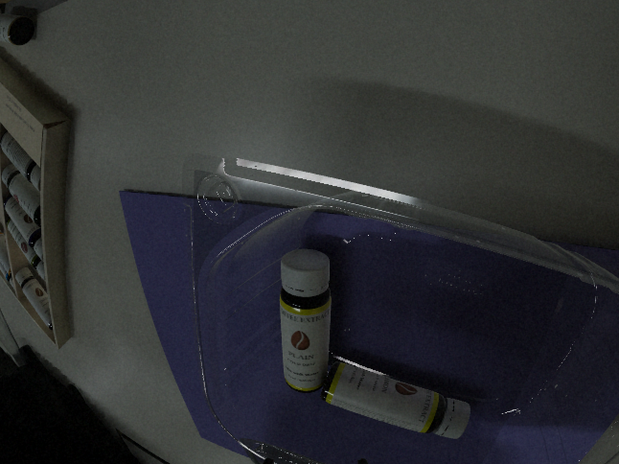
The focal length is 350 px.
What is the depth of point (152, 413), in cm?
33.0
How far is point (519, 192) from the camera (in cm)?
12.5
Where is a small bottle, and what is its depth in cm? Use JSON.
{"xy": [311, 375], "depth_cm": 16.6}
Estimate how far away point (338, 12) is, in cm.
12.3
